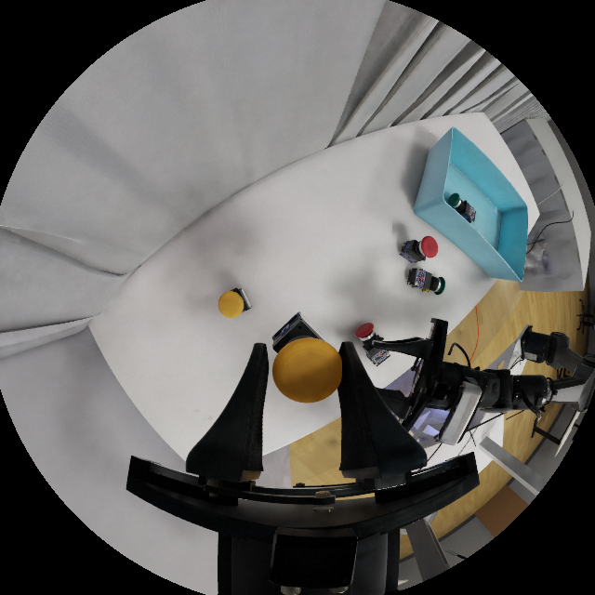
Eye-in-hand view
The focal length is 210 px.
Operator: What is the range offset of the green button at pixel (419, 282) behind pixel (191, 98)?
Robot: 24.8 cm
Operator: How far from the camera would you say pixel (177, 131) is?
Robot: 13.6 cm
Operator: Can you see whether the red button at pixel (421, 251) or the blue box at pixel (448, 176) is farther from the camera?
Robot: The blue box
